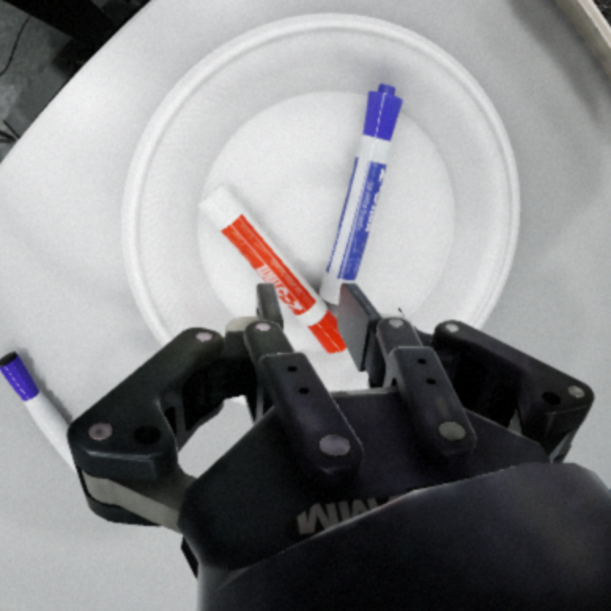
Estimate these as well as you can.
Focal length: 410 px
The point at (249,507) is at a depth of 6.9 cm.
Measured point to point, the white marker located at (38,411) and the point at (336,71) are 28.2 cm apart.
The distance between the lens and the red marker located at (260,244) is 20.8 cm.
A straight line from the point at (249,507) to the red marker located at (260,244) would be 15.6 cm long.
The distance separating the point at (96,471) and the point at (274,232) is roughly 17.1 cm.
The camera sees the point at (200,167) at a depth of 19.8 cm.
